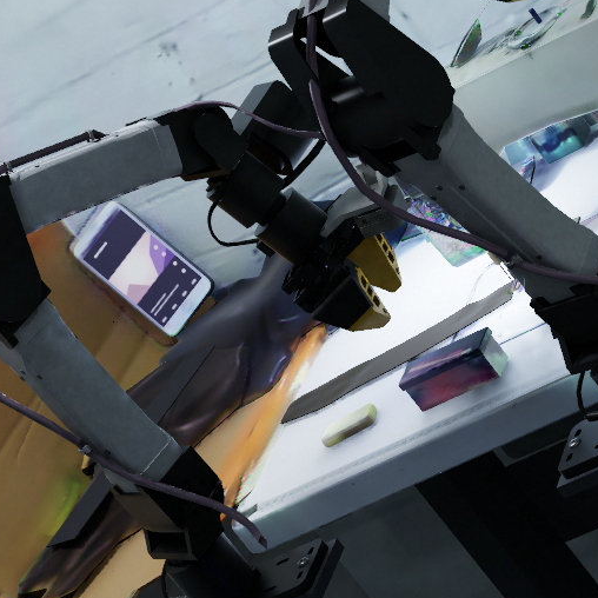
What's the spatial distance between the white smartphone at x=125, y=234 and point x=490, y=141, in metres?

around 0.7 m

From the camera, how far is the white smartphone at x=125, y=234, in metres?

around 3.5 m

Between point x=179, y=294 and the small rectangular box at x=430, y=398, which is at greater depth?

point x=179, y=294

